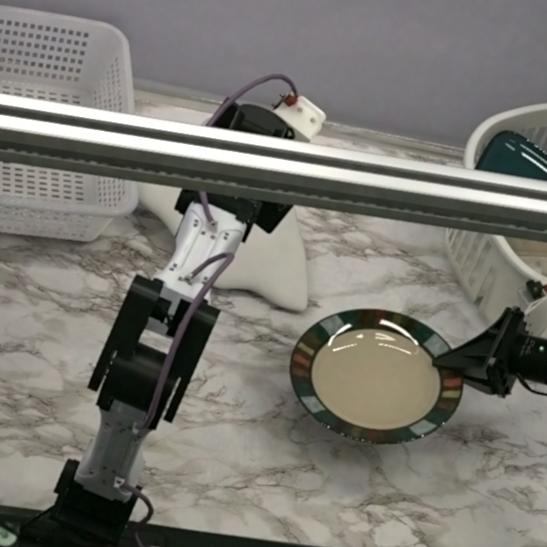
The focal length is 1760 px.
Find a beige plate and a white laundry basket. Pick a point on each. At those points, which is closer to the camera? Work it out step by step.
Beige plate: at (345, 381), depth: about 222.3 cm
White laundry basket: at (528, 114), depth: about 253.5 cm
Depths: 222.3 < 253.5
Closer to the camera: beige plate
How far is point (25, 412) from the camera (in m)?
2.11
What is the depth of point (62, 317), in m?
2.22
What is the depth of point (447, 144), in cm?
269.0
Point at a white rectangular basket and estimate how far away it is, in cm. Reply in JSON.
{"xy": [102, 47], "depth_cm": 243.0}
